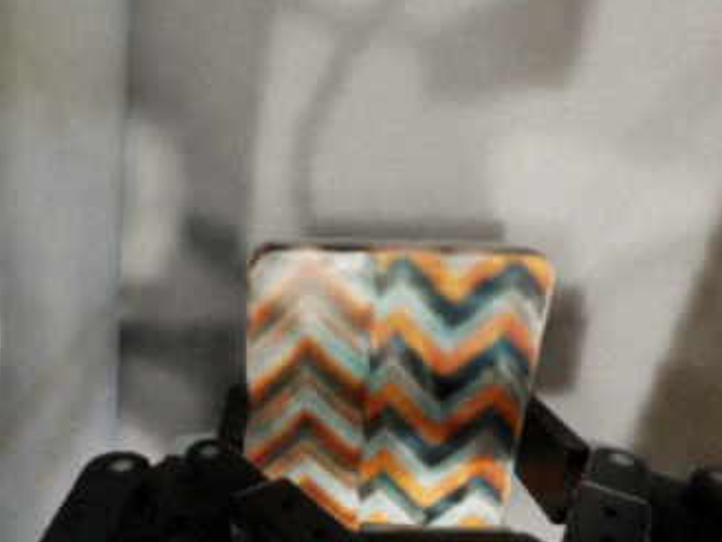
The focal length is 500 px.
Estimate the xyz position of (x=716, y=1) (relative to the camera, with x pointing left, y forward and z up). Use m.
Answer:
(-0.093, 0.170, 0.071)

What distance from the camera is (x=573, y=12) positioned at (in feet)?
0.539

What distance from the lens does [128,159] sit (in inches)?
5.95

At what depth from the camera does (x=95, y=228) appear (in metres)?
0.132

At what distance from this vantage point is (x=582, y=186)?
175 mm

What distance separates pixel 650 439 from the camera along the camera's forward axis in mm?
197

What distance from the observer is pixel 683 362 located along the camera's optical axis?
192 mm

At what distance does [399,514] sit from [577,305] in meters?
0.091

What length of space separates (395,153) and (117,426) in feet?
0.440

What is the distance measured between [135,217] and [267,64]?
0.061m

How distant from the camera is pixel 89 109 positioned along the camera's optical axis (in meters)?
0.122

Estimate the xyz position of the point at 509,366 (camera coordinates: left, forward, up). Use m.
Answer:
(-0.038, 0.145, -0.029)

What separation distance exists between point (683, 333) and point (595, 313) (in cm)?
3.1

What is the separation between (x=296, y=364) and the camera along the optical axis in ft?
0.443

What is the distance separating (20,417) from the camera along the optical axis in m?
0.096

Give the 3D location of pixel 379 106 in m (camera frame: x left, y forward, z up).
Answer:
(-0.002, 0.160, 0.046)
